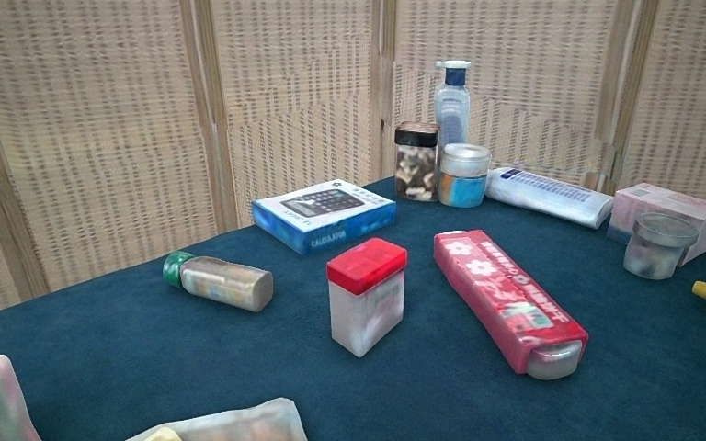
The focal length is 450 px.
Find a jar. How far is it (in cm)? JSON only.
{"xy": [461, 189], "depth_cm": 64.4}
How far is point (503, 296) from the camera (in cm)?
40.3
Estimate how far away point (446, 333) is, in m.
0.406
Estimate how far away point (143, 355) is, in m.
0.382
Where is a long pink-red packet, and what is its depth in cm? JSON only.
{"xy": [529, 344], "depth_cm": 34.7}
